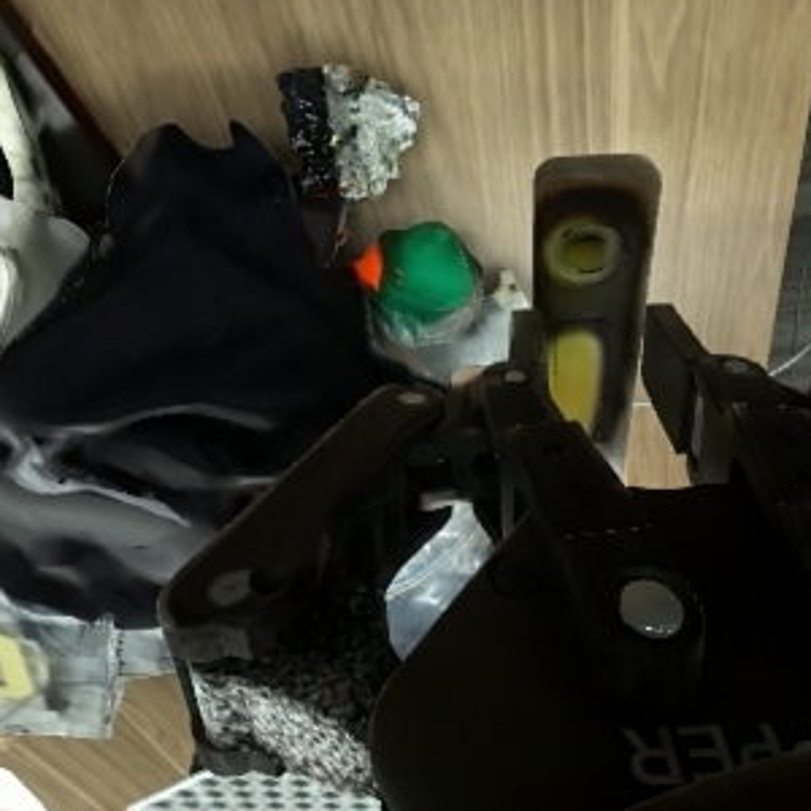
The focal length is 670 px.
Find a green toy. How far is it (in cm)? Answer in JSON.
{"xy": [404, 263], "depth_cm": 40.4}
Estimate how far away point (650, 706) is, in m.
0.06
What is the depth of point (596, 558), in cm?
7.3
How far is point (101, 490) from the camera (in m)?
0.36
